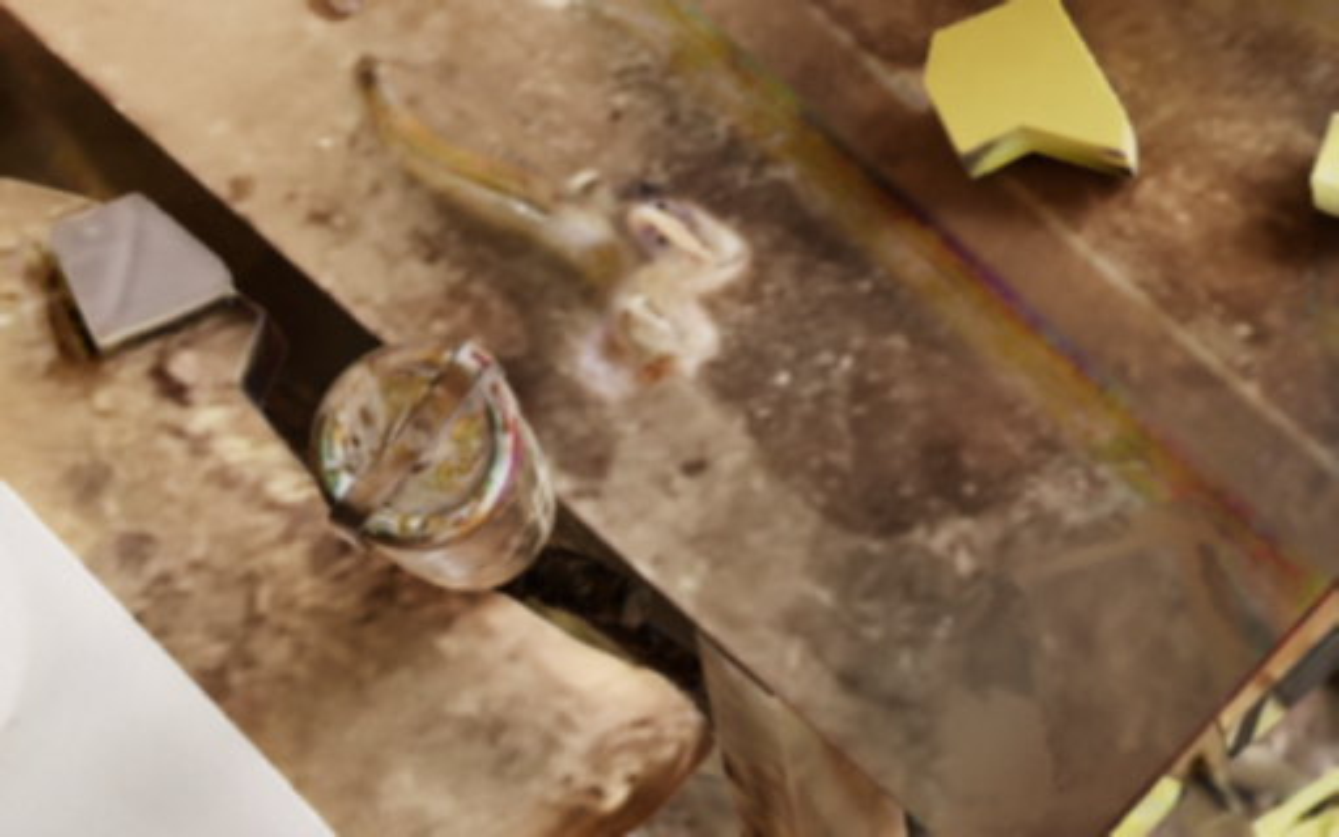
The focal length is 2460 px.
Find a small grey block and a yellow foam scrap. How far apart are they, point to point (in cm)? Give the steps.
Small grey block: at (147, 291), depth ~ 116.2 cm
Yellow foam scrap: at (1010, 51), depth ~ 104.3 cm
Gap across the image ~ 40.3 cm
Depth gap = 116.2 - 104.3 = 11.9 cm
Total distance = sqrt(gap across the image**2 + depth gap**2) = sqrt(40.3**2 + 11.9**2) = 42.0 cm
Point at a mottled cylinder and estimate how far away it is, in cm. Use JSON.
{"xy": [458, 500], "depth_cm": 92.2}
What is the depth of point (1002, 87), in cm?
103.7
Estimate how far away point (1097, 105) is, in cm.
101.9
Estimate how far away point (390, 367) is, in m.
0.936
